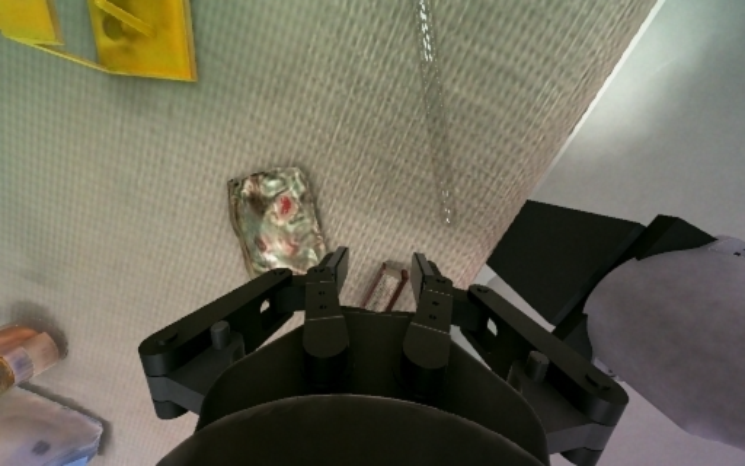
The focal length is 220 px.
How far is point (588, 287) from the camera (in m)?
0.25
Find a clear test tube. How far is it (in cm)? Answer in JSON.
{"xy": [425, 48], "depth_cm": 18.1}
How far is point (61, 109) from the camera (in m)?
0.23
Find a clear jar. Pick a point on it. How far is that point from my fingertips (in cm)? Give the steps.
Where the fingertips would meet: pixel (379, 265), depth: about 15.5 cm
Clear jar: pixel (41, 353), depth: about 29.4 cm
Forward = object depth - fingertip depth = 29.4 - 15.5 = 13.9 cm
Right of the fingertips: about -44.4 cm
Down from the fingertips: about 13.7 cm
Straight-line distance = sqrt(forward^2 + right^2 + down^2) = sqrt(13.9^2 + (-44.4)^2 + 13.7^2) = 48.5 cm
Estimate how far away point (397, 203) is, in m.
0.24
